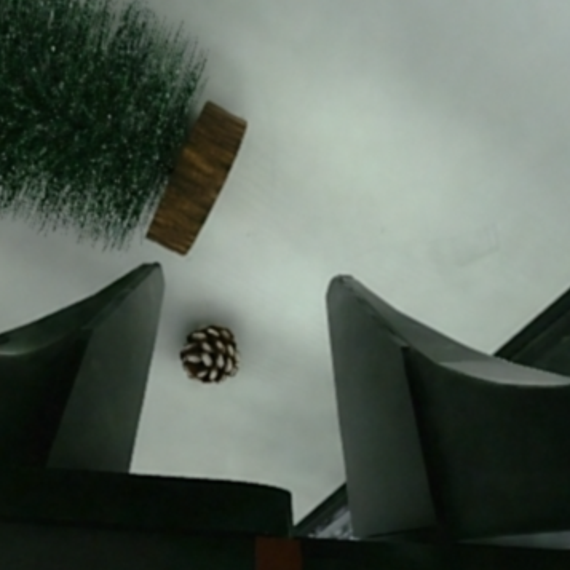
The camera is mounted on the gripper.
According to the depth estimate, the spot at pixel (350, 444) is 12.0cm from the camera.
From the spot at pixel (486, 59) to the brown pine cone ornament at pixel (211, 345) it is 21.1cm.
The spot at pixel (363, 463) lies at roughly 10.9cm from the camera.
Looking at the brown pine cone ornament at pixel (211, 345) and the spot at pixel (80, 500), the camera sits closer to the spot at pixel (80, 500).
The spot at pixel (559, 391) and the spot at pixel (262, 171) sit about 22.2cm from each other.
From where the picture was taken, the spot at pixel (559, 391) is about 5.1cm away.
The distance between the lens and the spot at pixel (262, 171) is 25.5cm.
